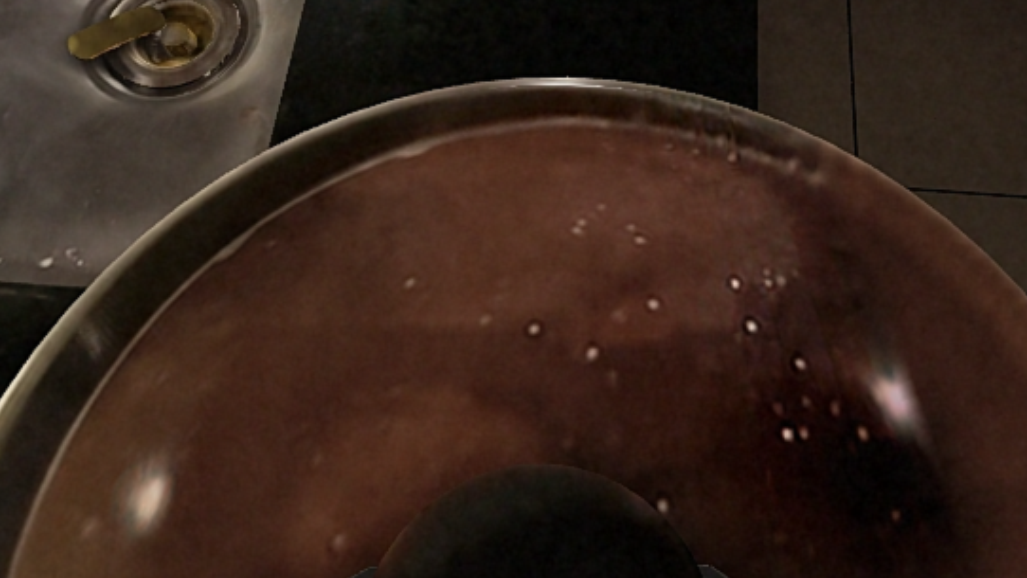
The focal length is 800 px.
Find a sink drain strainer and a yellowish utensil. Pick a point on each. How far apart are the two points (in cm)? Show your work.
Sink drain strainer: pixel (146, 59), depth ≈ 50.9 cm
Yellowish utensil: pixel (124, 31), depth ≈ 49.9 cm
Offset across the image ≈ 1.7 cm
Depth offset = 50.9 - 49.9 = 1.0 cm
Total distance = √(offset across the image² + depth offset²) = √(1.7² + 1.0²) = 2.0 cm
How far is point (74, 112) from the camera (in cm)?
47.3
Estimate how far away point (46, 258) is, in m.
0.432
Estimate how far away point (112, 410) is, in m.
0.151
